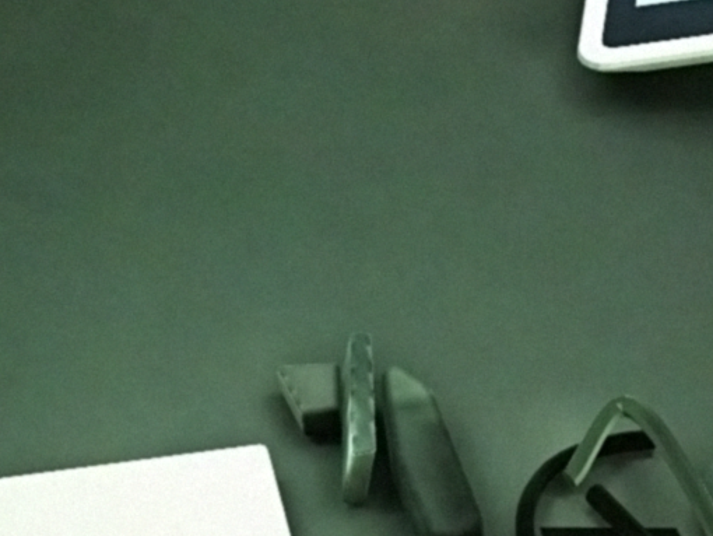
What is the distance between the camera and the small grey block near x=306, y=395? 1.8 m
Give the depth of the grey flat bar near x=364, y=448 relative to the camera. 1.7 m
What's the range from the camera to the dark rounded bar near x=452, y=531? 1.7 m
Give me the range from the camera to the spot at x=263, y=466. 1.8 m
